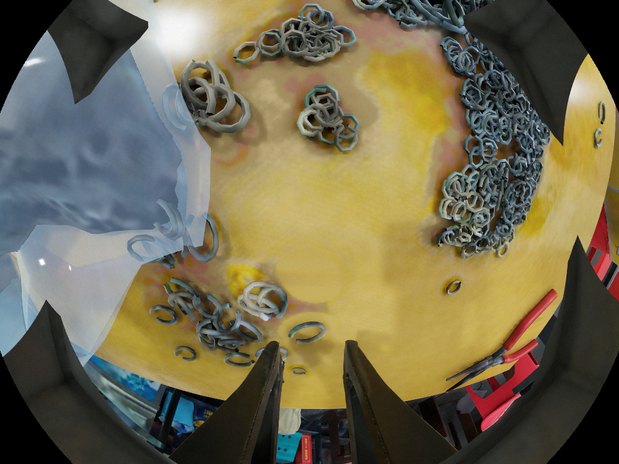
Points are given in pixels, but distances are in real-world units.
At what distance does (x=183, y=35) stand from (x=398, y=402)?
0.137 metres

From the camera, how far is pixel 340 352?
11.3 cm

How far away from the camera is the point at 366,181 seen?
7.4 centimetres

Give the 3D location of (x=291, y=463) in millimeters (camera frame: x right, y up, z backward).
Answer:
(-113, -1464, -907)

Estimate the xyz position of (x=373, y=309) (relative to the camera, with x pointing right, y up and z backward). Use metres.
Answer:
(0.029, -0.036, -0.099)

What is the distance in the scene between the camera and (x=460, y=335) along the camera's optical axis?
11.4 centimetres

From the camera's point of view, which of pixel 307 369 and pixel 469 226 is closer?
pixel 469 226

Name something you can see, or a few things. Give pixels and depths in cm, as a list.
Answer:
- open metal ring (301, 341): 10.4 cm
- red handled pliers (512, 339): 11.8 cm

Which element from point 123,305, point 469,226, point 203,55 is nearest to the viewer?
point 203,55

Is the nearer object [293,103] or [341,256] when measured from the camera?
[293,103]

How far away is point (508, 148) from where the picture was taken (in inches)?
2.62

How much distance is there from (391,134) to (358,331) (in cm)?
9.0

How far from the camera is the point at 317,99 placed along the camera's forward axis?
0.200 ft

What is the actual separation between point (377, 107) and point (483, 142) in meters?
0.045

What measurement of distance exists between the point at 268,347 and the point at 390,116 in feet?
0.322

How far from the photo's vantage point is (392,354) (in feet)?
0.382

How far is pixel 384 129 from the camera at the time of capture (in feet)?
0.219

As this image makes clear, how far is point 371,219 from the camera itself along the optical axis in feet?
0.262
